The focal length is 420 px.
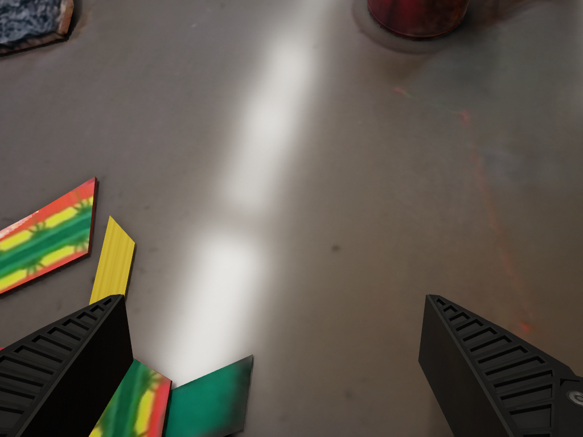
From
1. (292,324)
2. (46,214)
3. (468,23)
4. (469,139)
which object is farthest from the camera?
(468,23)

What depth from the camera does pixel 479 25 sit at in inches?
15.02

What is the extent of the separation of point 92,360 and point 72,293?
0.185 metres

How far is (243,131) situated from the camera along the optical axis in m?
0.335

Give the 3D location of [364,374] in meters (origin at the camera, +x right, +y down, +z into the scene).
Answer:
(0.045, 0.097, 0.263)

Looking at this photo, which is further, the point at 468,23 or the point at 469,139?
the point at 468,23

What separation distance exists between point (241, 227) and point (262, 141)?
0.074 meters

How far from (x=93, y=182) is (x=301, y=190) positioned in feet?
0.500

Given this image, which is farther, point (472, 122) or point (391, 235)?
point (472, 122)

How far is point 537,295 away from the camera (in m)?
0.284

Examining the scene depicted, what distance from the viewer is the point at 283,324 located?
0.276 meters

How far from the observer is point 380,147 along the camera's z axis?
330mm

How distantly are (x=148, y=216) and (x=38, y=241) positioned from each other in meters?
0.075

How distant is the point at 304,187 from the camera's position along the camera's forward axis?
0.315 m

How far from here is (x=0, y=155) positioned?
32.6 cm

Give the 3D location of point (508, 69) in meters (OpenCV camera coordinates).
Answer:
(0.185, -0.127, 0.361)

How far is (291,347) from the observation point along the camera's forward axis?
27.0 cm

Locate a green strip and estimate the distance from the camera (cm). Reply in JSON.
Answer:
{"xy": [221, 395], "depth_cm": 25.5}

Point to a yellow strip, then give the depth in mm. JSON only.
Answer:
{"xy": [108, 269], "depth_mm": 285}

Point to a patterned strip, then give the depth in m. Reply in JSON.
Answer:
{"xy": [23, 258], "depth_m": 0.287}
